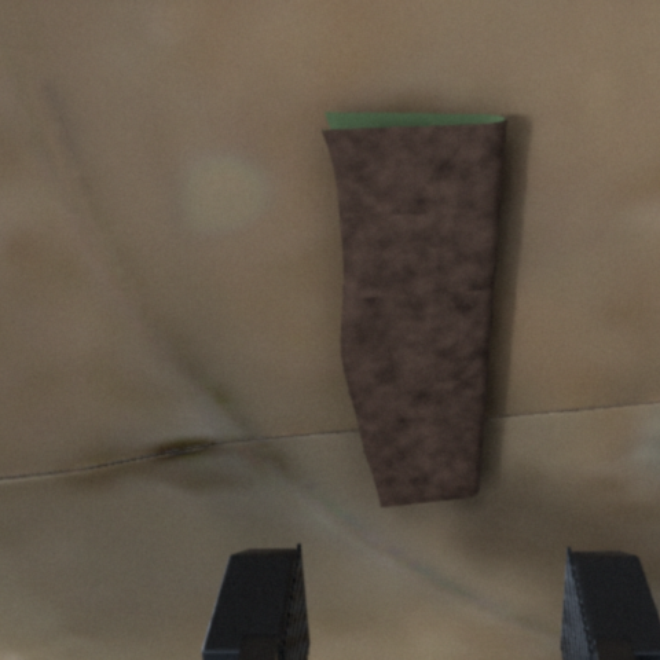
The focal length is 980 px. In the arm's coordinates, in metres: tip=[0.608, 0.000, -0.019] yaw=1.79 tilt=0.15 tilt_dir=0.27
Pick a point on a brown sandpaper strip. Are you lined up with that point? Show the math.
Brown sandpaper strip: pixel (439, 312)
Where the gripper would land: (431, 493)
Gap right in the picture ≈ 0.001 m
Gap up in the picture ≈ 0.032 m
Picture right, in the arm's axes = (cos(yaw), sin(yaw)) = (cos(1.79), sin(1.79)) = (-0.217, 0.976)
Picture up, in the arm's axes = (-sin(yaw), cos(yaw)) = (-0.976, -0.217)
Move = gap right × picture right + gap up × picture up = 0.001 × (-0.217, 0.976) + 0.032 × (-0.976, -0.217) = (-0.031, -0.006) m
Goal = tip + move = (0.608, 0.000) + (-0.031, -0.006) = (0.577, -0.006) m
Length of the move = √((-0.031)² + (-0.006)²) = 0.032 m
Lined up (within 0.02 m)? 0.032 ≥ 0.02, so no
